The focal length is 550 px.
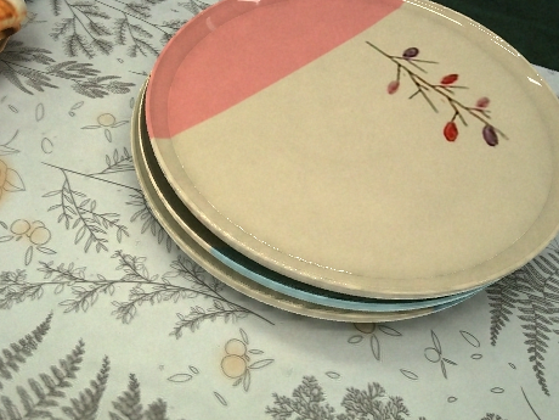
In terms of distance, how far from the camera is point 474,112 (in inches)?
11.24

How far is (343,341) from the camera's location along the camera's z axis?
23.8 centimetres

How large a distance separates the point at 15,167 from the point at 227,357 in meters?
0.14

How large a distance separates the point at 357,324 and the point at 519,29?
28.1cm

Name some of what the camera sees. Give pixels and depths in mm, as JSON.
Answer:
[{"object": "round plate", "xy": [446, 201], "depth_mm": 248}]

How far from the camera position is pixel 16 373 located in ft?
0.69

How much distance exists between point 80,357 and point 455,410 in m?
0.15

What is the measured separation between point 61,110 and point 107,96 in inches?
1.02

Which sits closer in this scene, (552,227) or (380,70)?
(552,227)

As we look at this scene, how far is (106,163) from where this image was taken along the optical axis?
0.902ft

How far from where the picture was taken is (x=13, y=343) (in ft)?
0.71

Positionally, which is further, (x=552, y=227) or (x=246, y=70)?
(x=246, y=70)

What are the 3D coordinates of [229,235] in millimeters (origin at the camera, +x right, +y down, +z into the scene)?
(-20, 10, 217)

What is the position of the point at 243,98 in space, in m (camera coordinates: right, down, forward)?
(-0.018, -0.056, 0.274)

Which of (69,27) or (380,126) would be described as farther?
(69,27)

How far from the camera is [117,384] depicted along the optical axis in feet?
0.70

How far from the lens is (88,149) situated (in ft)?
0.91

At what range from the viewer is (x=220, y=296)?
0.24m
